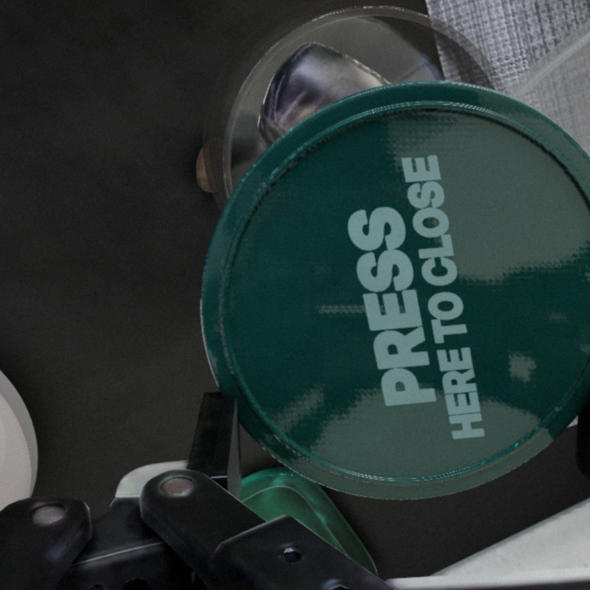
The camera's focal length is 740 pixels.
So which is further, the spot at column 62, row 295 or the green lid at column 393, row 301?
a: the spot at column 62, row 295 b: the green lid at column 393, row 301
a
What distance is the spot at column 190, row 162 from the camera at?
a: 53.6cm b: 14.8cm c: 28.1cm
c
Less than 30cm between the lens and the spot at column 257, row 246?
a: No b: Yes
b
